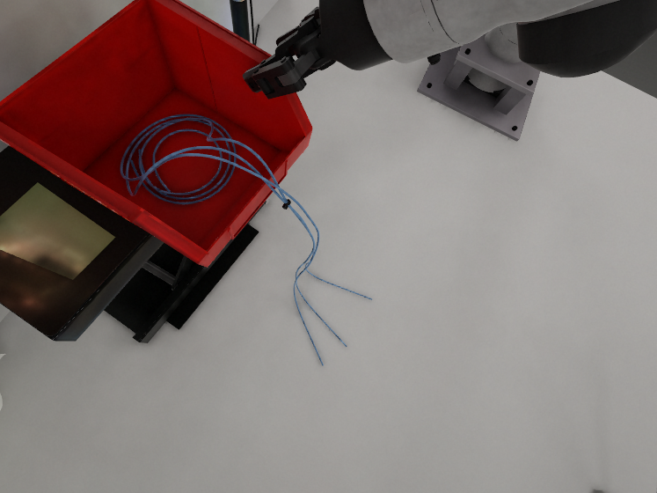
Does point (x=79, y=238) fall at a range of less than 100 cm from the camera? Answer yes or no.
Yes.

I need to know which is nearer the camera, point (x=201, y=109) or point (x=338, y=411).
point (x=201, y=109)

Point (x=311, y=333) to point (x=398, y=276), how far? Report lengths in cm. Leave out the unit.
23.8

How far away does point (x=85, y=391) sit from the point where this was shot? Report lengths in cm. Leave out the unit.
61.7

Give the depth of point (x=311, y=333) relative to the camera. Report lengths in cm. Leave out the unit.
71.0

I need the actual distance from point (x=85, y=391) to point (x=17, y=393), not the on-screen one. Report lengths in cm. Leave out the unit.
11.2

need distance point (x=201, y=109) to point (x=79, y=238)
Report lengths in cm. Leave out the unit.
23.3

